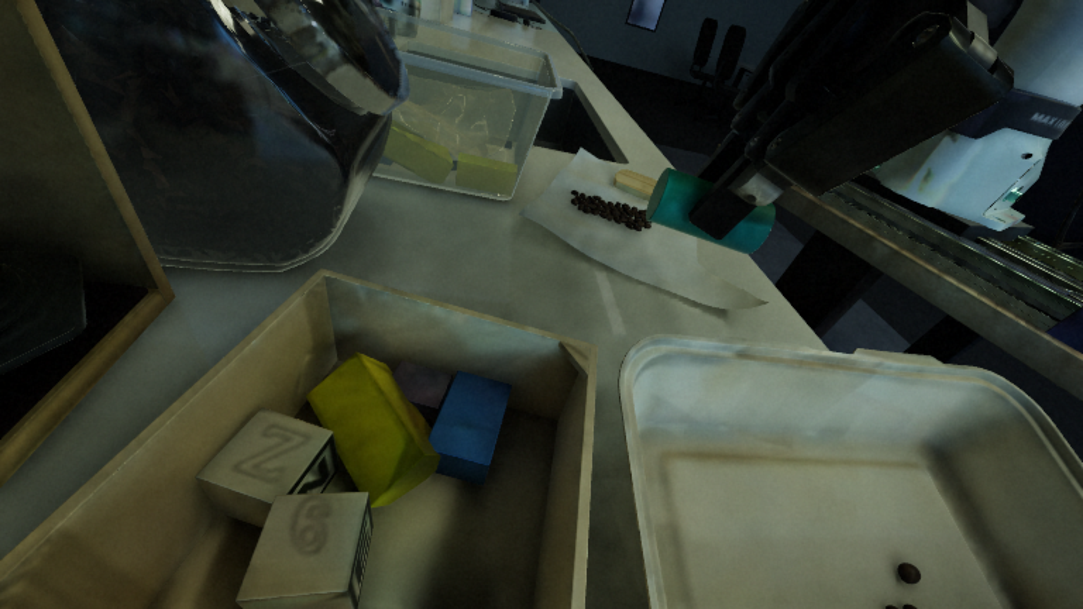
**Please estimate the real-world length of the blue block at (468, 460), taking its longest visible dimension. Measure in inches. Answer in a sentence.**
Physically, the blue block at (468, 460) is about 1.9 inches in length.

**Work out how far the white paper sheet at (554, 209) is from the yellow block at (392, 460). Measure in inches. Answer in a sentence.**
The white paper sheet at (554, 209) and the yellow block at (392, 460) are 12.2 inches apart.

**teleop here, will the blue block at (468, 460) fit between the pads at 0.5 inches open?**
No.

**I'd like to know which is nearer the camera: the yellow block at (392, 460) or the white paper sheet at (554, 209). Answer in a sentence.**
Of the yellow block at (392, 460) and the white paper sheet at (554, 209), the lower depth value goes to the yellow block.

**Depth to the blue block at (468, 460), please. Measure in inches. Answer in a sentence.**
In this image, the depth of the blue block at (468, 460) is roughly 6.5 inches.

